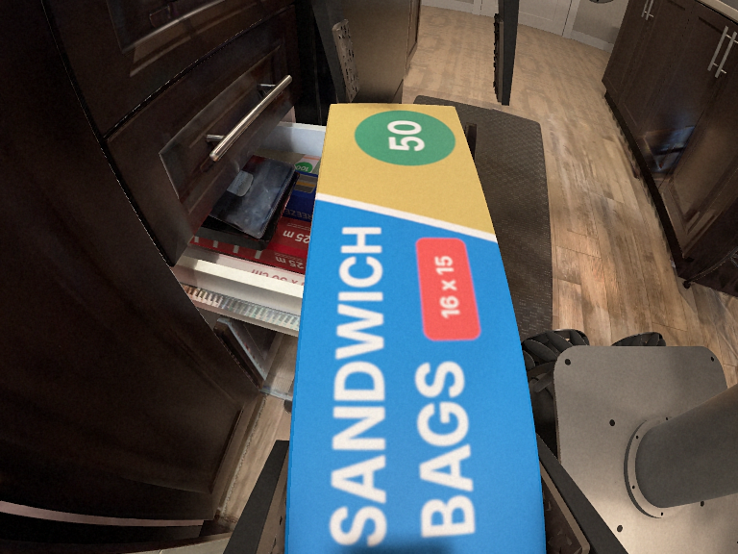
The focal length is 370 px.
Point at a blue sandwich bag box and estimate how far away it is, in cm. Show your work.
Pixel: (429, 331)
Edge pixels: (299, 328), (517, 328)
Span in the image = 517 - 299 = 218 px
Actual span ≈ 6.3 cm
Depth = focal length * actual span / span in the image = 370 * 6.3 / 218 = 10.7 cm
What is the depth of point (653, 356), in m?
0.573
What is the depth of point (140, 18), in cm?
21.8
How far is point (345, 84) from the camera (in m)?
0.181
